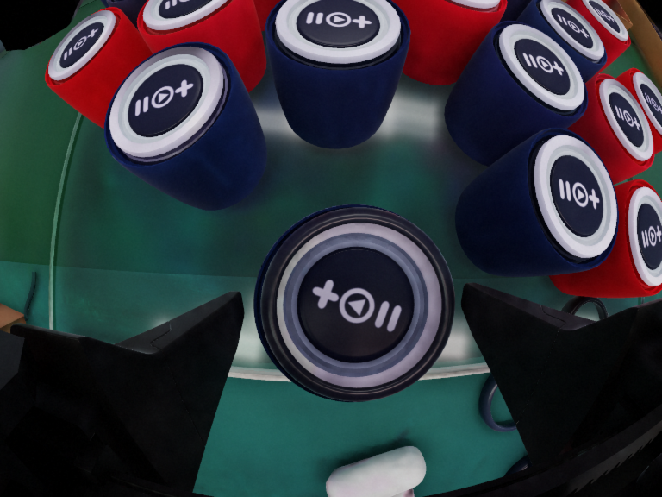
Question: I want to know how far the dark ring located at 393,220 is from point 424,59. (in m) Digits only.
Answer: 0.174

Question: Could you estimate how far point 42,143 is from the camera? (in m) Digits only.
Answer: 0.252

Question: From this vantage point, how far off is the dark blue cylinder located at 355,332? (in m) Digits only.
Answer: 0.116

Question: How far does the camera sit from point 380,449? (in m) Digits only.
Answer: 0.229

